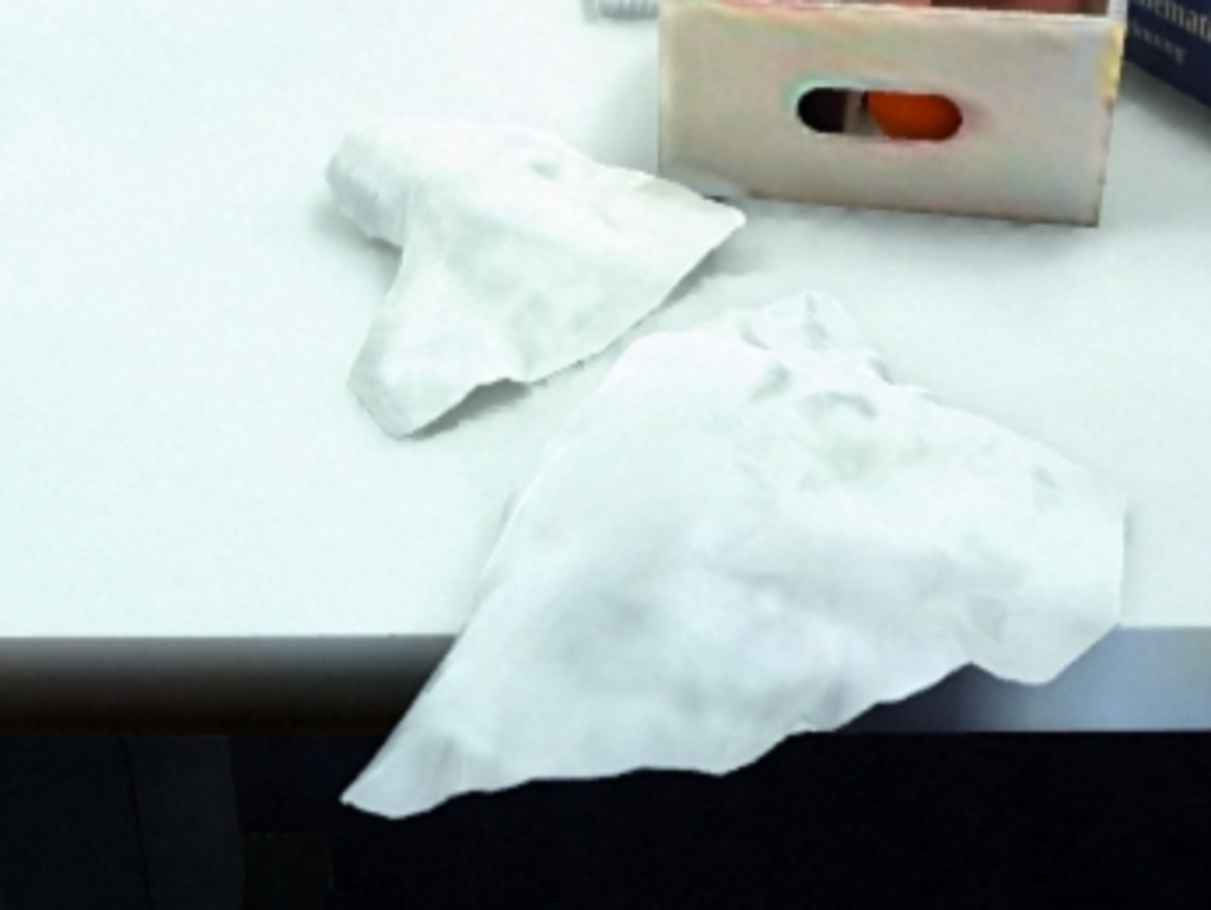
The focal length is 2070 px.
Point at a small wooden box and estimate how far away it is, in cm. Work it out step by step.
Location: (757, 75)
Endpoints: (658, 18), (1119, 57)
Apparent size = √((1119 − 658)² + (57 − 18)²) = 463 px
Actual size ≈ 13.0 cm
Depth = focal length × actual size ÷ apparent size = 2070 × 13.0 ÷ 463 = 58.1 cm
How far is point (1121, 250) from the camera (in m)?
0.59
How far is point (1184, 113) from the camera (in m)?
0.67
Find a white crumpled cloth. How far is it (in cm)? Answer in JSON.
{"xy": [523, 274], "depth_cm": 56.6}
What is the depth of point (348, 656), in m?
0.46
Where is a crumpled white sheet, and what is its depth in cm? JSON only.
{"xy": [806, 481], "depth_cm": 46.2}
